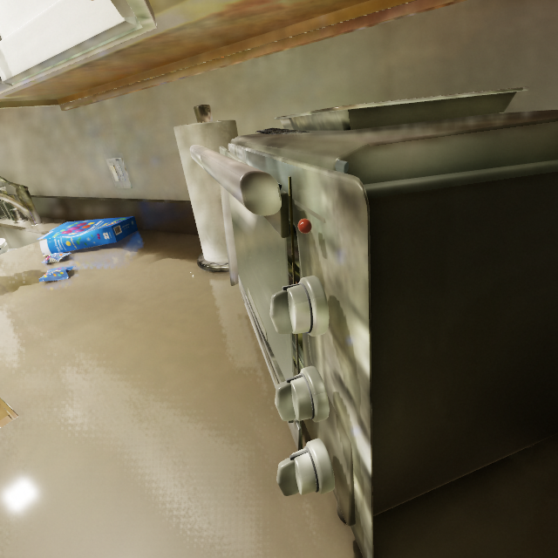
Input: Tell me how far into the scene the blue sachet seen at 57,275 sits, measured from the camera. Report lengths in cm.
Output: 83.2
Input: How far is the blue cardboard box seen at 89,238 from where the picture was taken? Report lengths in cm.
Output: 100.6
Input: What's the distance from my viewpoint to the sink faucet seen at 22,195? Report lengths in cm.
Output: 143.4
